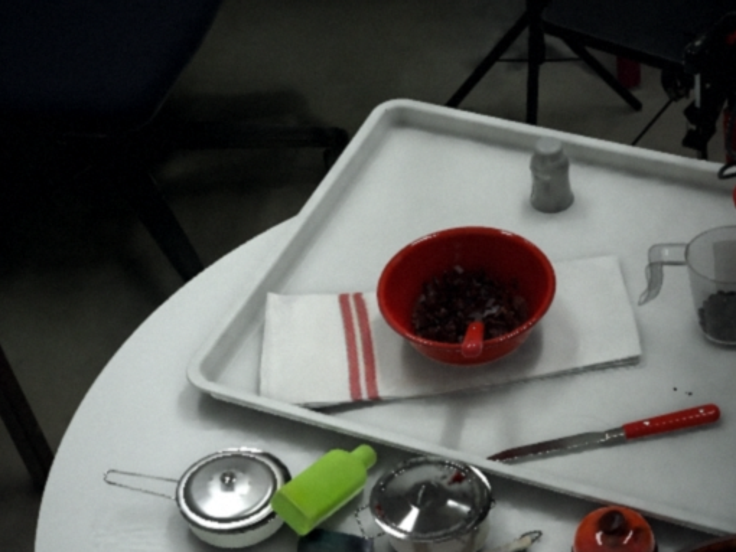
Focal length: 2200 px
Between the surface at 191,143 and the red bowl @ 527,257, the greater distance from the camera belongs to the surface at 191,143.
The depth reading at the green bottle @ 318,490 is 1.87 m.
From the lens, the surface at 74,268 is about 3.31 m away.
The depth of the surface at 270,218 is 3.34 m.
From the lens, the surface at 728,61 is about 2.21 m away.
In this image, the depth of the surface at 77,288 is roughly 3.27 m.
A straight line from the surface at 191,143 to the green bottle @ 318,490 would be 1.48 m long.
